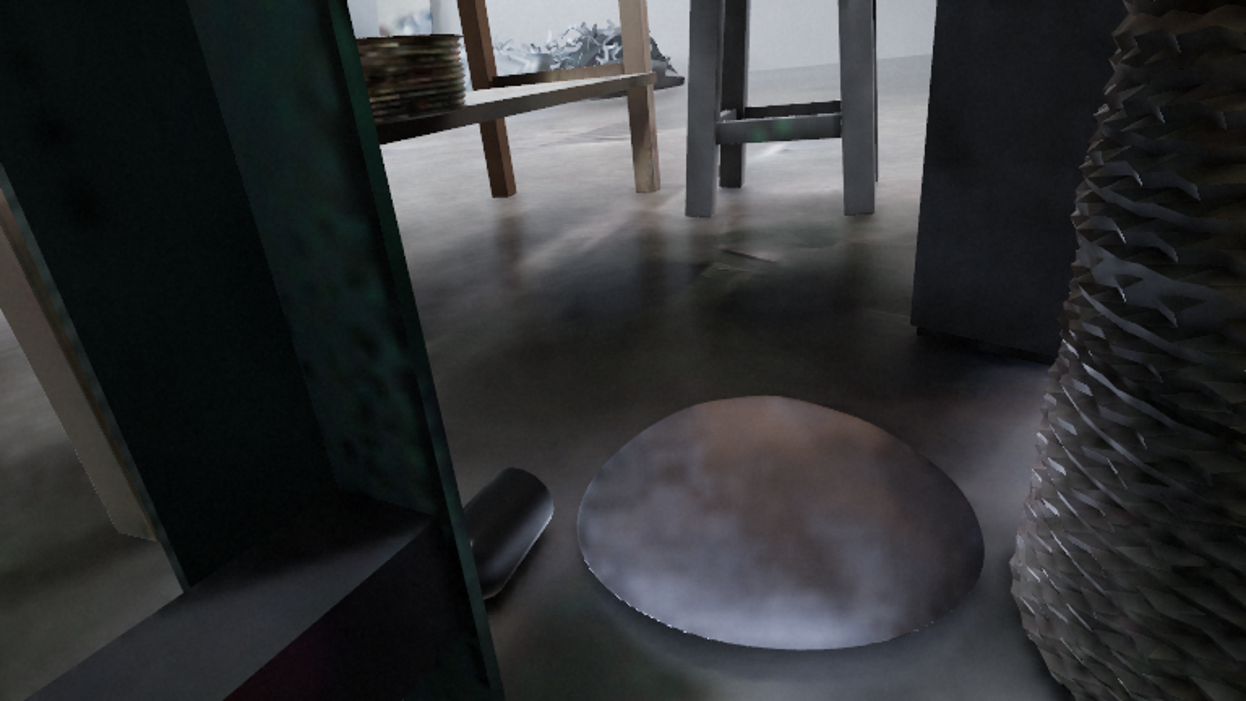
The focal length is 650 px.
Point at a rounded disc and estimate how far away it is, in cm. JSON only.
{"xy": [779, 549], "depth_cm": 36.4}
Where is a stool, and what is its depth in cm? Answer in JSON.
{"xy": [716, 112], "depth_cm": 104.0}
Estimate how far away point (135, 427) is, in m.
0.146
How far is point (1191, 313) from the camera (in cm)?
19.0
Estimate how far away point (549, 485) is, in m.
0.445
